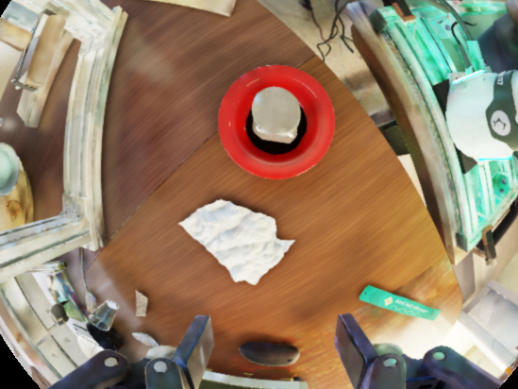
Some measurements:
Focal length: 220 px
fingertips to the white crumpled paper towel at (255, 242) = 21 cm.
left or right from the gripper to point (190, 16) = Left.
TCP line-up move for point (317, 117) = Right: 6 cm; up: 17 cm.
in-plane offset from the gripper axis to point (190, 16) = Left: 14 cm; up: 37 cm.
